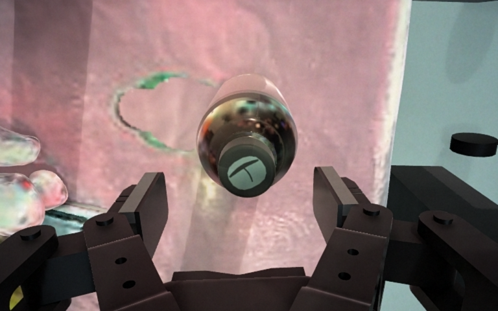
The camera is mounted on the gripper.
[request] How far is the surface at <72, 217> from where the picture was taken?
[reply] approx. 38.6cm
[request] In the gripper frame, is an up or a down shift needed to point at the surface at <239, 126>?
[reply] up
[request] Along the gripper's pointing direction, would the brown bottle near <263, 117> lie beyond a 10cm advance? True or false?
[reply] false
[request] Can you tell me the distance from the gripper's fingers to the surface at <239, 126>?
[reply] approx. 5.4cm
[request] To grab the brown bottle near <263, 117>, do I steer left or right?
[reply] right
